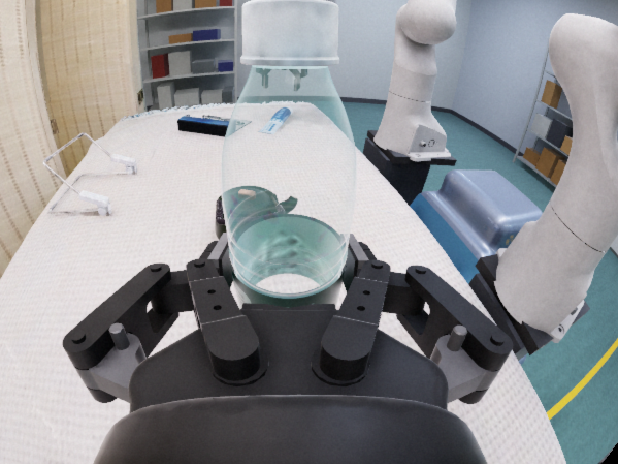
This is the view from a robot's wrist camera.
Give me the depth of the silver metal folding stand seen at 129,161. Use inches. 18.6 in
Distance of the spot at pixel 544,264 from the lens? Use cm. 25.8 cm
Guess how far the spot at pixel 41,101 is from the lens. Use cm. 40.4 cm
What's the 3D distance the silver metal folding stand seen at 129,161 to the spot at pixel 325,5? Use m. 0.561 m
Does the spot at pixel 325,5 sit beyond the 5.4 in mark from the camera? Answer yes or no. No
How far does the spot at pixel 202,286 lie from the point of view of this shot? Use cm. 8.4 cm
